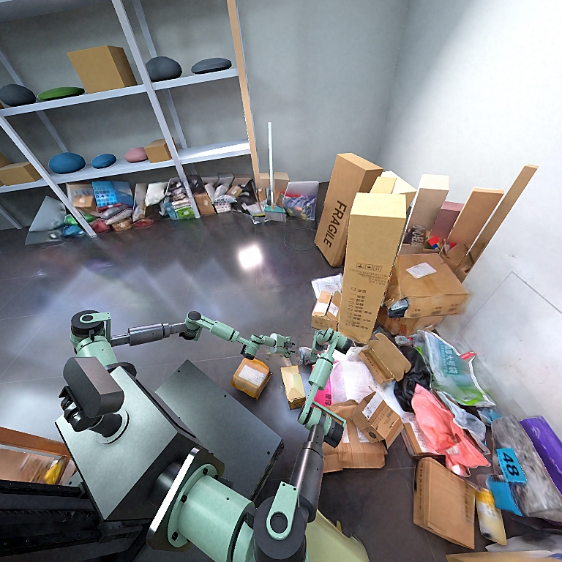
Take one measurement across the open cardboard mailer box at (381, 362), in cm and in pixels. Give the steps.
Real span ~ 19.2 cm
Edges: (371, 373), (397, 348)
Apparent span = sqrt((397 - 371)**2 + (373 - 348)**2) = 36 px
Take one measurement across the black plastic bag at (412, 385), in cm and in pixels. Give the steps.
Real span ~ 30.5 cm
Edges: (410, 412), (417, 349)
Apparent span = sqrt((417 - 410)**2 + (412 - 349)**2) = 63 px
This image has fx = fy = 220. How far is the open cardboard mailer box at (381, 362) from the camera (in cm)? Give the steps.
Depth = focal length * real span / apparent span = 220 * 19.2 / 36 = 117.3 cm
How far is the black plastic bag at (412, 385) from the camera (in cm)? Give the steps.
Depth = focal length * real span / apparent span = 220 * 30.5 / 63 = 106.5 cm
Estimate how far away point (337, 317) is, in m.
1.35
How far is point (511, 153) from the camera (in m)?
1.37
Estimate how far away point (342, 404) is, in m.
1.10
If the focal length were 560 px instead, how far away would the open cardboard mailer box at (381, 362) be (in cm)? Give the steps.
Depth = focal length * real span / apparent span = 560 * 19.2 / 36 = 298.7 cm
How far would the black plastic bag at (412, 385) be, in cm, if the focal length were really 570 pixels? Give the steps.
Depth = focal length * real span / apparent span = 570 * 30.5 / 63 = 276.0 cm
